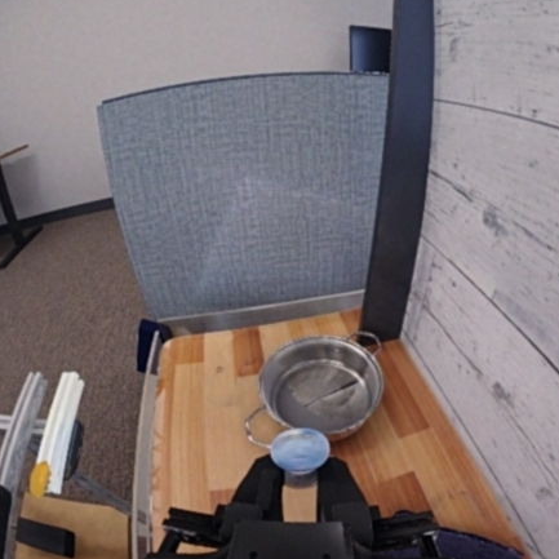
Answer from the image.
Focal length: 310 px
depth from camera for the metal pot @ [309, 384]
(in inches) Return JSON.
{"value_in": 10.5}
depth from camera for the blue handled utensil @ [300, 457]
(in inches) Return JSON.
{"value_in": 3.9}
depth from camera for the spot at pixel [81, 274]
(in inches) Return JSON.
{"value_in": 58.5}
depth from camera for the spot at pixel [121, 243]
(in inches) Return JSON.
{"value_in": 68.8}
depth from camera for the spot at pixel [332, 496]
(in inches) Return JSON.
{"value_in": 3.7}
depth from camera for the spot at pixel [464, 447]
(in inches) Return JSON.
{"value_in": 7.5}
